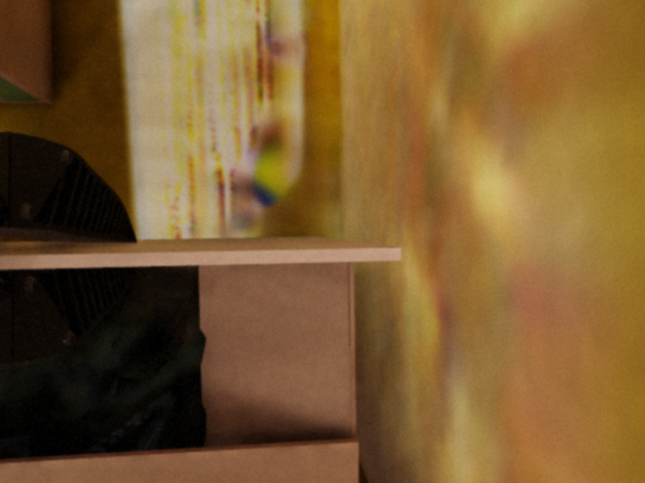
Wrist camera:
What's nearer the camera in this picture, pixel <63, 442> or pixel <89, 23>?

Looks like pixel <63, 442>.

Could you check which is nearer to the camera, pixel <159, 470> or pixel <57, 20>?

Pixel <159, 470> is closer to the camera.

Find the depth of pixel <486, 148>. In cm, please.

Roughly 10.3 cm from the viewpoint.

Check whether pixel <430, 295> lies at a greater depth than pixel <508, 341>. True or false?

True

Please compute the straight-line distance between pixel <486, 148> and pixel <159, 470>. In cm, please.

Estimated: 11.8 cm.

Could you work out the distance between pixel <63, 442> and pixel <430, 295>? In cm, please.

About 13.0 cm.

